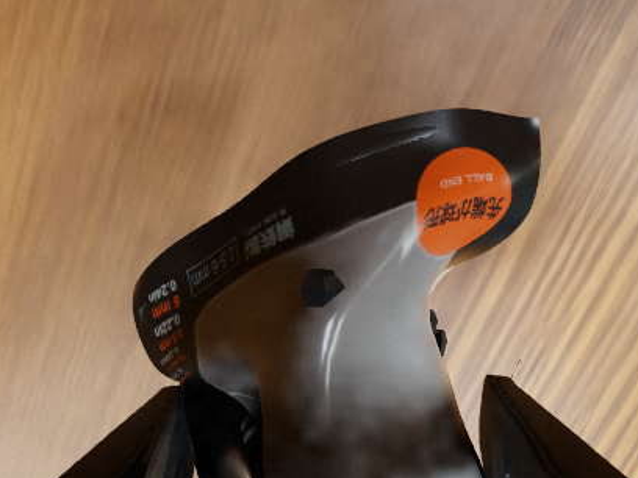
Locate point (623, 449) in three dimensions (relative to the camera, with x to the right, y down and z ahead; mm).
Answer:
(98, 68, 184)

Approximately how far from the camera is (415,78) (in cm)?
14.4

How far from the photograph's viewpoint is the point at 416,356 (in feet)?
0.274

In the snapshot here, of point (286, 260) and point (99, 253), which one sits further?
point (99, 253)

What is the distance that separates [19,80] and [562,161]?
0.451 ft

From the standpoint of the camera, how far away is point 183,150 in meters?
0.149

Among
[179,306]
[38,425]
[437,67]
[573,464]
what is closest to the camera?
[573,464]

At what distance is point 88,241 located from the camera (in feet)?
0.515

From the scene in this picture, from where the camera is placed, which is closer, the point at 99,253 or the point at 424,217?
the point at 424,217

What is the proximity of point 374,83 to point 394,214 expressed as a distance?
75mm

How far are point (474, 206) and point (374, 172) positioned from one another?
0.015 m

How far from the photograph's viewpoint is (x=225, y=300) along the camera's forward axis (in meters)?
0.087

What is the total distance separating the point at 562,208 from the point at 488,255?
0.024 metres

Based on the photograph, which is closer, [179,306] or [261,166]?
[179,306]

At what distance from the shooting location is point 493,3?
0.139m

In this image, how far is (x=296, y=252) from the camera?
0.081 metres

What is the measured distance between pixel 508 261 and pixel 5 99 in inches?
5.33

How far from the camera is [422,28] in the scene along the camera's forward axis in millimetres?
140

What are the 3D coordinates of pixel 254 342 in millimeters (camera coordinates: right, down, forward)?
(-9, 14, 79)

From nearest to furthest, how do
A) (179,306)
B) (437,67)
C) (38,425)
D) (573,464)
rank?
(573,464), (179,306), (437,67), (38,425)

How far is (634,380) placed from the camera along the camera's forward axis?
17.5cm

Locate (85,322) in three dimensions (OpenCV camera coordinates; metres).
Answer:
(-0.063, 0.023, 0.164)

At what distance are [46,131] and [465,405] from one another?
13.8 centimetres
